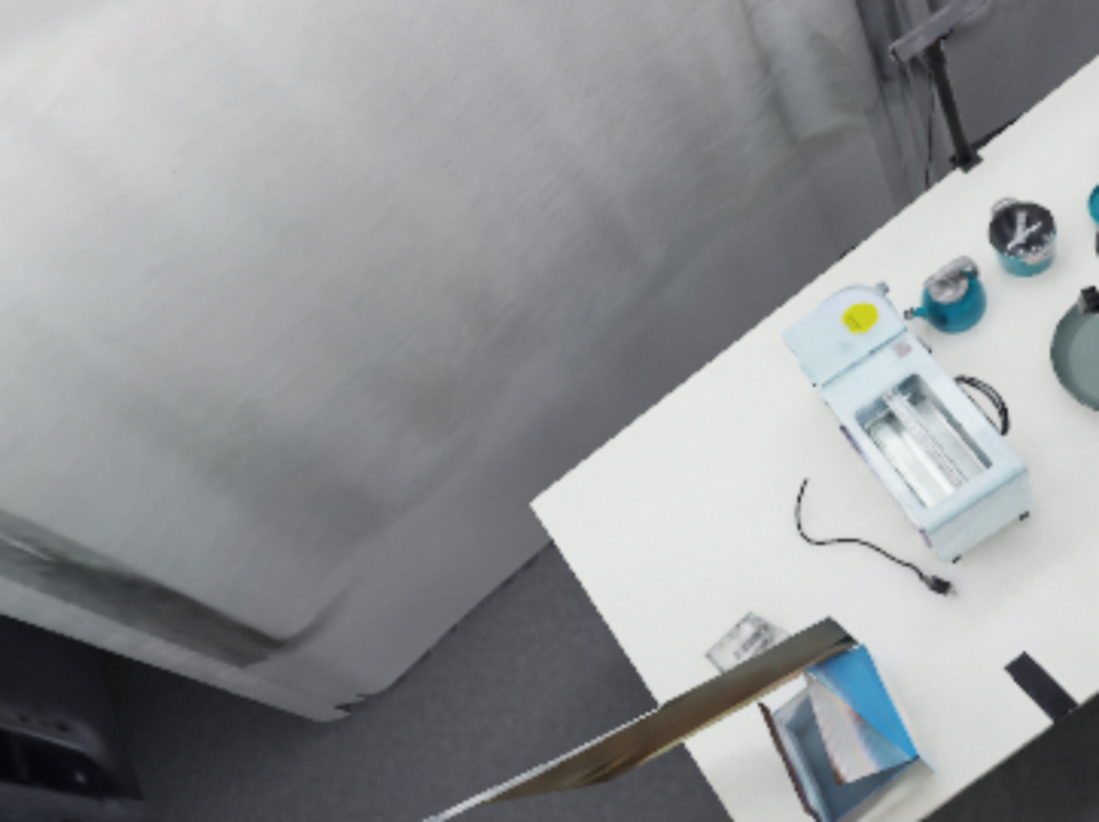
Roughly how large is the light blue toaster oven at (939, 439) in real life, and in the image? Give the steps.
Real size ≈ 48.4 cm
Opposite edges: (831, 295), (1004, 526)
Size in pixels = √((1004 − 831)² + (526 − 295)²) = 289 px
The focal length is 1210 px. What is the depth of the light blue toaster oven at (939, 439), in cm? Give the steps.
Depth = focal length × real size ÷ size in pixels = 1210 × 48.4 ÷ 289 = 202.6 cm
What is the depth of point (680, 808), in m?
2.88
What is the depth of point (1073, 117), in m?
2.28
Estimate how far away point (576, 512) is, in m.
2.40
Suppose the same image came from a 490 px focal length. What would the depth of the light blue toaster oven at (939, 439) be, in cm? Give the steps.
Depth = focal length × real size ÷ size in pixels = 490 × 48.4 ÷ 289 = 82.1 cm
